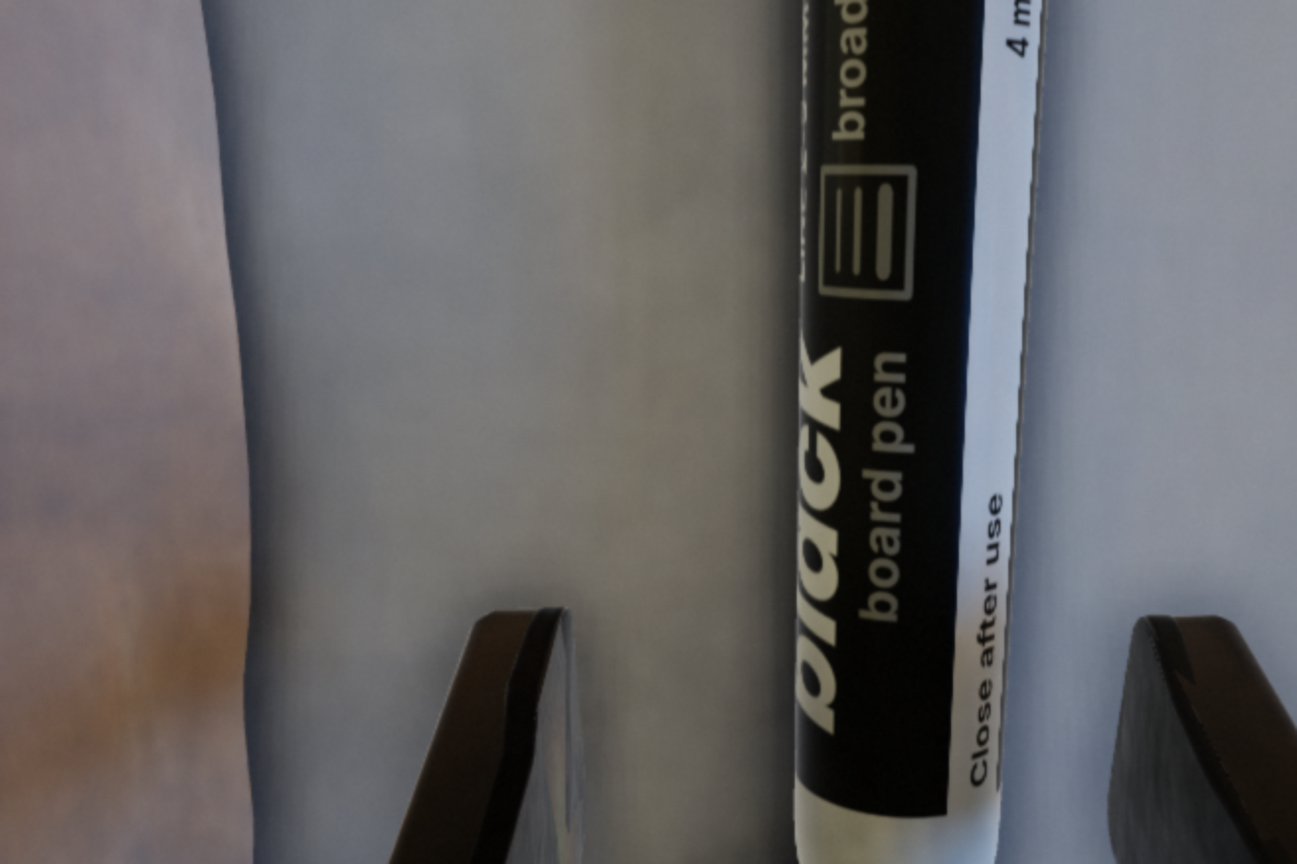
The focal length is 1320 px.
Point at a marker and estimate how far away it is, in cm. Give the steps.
Location: (880, 655)
Opposite edges: (799, 431), (1022, 433)
Apparent size = √((1022 - 799)² + (433 - 431)²) = 223 px
Real size ≈ 1.7 cm
Distance = focal length · real size / apparent size = 1320 · 1.7 / 223 = 10.1 cm
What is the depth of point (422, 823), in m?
0.075
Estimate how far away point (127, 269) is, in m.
0.098
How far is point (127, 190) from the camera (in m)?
0.098
